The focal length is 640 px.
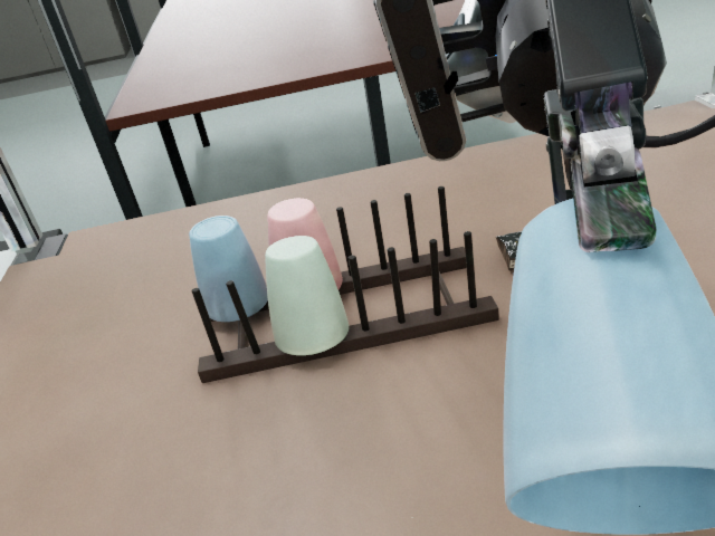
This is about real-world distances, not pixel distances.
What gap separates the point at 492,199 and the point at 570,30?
2.286 feet

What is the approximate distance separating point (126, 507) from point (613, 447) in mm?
494

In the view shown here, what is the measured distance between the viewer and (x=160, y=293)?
839mm

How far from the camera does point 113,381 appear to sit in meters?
0.701

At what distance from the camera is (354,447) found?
570 millimetres

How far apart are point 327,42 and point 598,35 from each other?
1.722 metres

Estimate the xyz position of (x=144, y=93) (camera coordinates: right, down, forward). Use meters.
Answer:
(-0.562, -0.462, 1.691)

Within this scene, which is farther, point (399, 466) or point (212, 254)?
point (212, 254)

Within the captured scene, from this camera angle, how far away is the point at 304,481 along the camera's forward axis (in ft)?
1.793

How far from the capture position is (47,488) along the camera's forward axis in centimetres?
58.6

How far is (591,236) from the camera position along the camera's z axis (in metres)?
0.207

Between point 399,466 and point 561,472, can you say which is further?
point 399,466

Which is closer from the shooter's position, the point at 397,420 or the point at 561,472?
the point at 561,472

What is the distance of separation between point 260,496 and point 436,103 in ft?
1.171

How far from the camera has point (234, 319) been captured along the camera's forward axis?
0.728 meters

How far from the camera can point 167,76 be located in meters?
1.804

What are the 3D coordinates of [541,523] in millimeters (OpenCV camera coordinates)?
(64, 88, 221)
